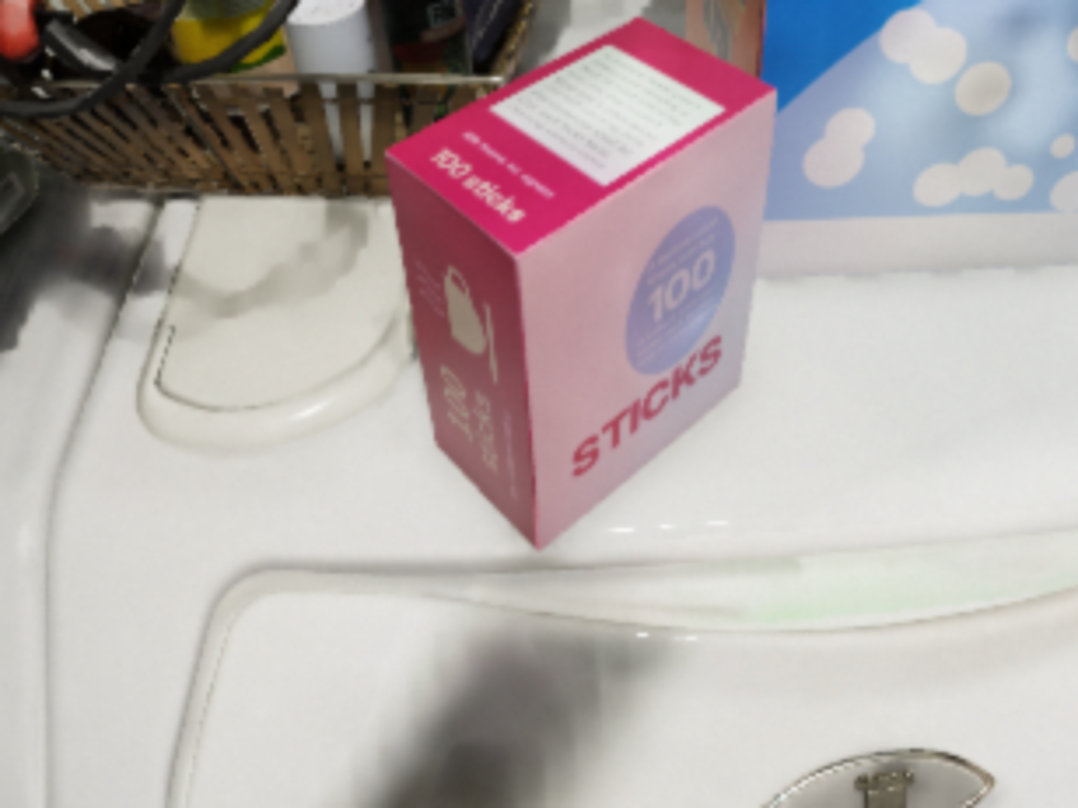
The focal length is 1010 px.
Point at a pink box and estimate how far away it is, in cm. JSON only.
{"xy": [523, 239], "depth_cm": 27.2}
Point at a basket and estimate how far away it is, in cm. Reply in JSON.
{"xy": [239, 141], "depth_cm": 48.0}
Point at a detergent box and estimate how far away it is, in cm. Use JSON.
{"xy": [1069, 26], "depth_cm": 35.8}
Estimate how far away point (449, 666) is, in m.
0.368
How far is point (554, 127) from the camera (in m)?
0.308
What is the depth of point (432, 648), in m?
0.370
